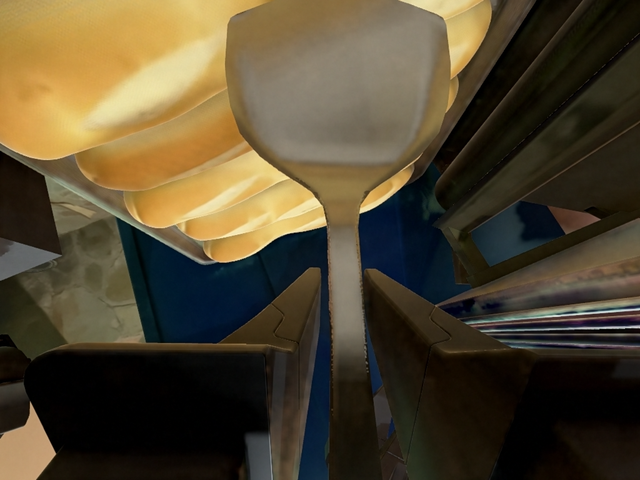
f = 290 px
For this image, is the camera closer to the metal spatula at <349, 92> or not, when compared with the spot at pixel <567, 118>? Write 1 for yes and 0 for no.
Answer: 1
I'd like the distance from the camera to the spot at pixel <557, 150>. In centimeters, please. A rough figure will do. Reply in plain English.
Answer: The estimated depth of the spot at pixel <557, 150> from the camera is 27 cm.
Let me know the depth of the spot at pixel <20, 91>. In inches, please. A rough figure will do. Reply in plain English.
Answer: The range from the camera to the spot at pixel <20, 91> is 5 in.
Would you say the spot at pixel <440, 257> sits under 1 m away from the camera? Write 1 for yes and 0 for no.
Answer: 1
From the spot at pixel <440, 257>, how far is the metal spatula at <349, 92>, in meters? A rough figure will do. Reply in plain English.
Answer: The metal spatula at <349, 92> lies at a distance from the spot at pixel <440, 257> of about 0.56 m.
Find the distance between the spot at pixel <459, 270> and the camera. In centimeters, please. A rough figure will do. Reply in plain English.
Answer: The spot at pixel <459, 270> is at a depth of 49 cm.
